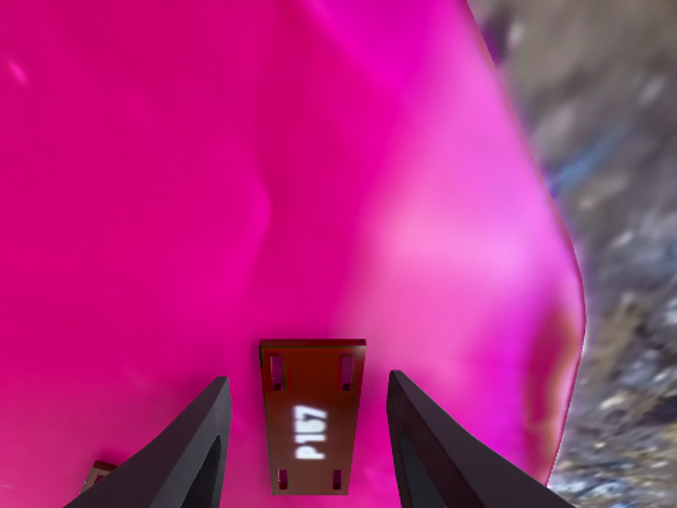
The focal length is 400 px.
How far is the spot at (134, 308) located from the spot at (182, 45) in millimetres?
65 mm
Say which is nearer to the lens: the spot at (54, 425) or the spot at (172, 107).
The spot at (172, 107)
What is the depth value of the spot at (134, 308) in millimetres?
98 mm
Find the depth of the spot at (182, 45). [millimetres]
67 mm
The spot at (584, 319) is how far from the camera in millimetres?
111 mm
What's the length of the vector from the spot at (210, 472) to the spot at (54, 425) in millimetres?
71 mm
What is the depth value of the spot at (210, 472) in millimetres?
93 mm
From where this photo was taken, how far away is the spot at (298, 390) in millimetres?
114 mm
